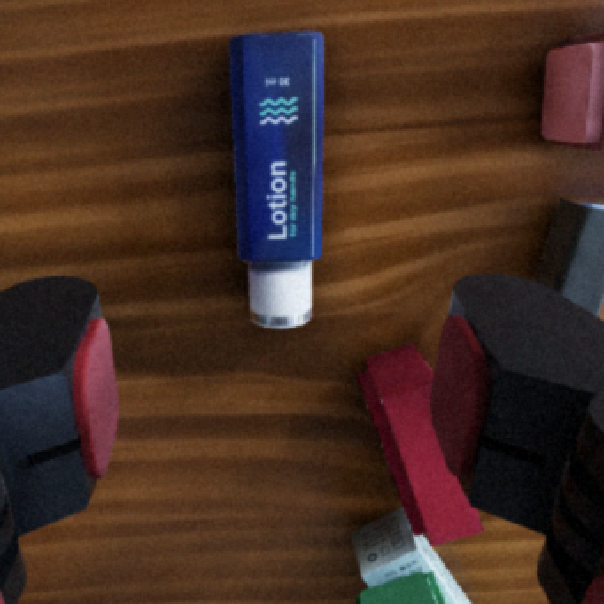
Operator: Estimate the distance from the camera to pixel (434, 0).
Robot: Around 7.4 in.
Operator: Please tell me the depth of the blue lotion bottle near (282, 202) as seen from the camera.
Robot: Around 7.1 in.
Operator: Measure the straight-line distance from the blue lotion bottle near (282, 202) to pixel (147, 204).
Robot: Around 2.0 in.
Operator: closest to cam between pixel (32, 356) and pixel (147, 204)?
Robot: Pixel (32, 356).
Operator: Which sits closer to the camera, pixel (252, 46) or pixel (101, 291), in this frame?
Robot: Pixel (252, 46).
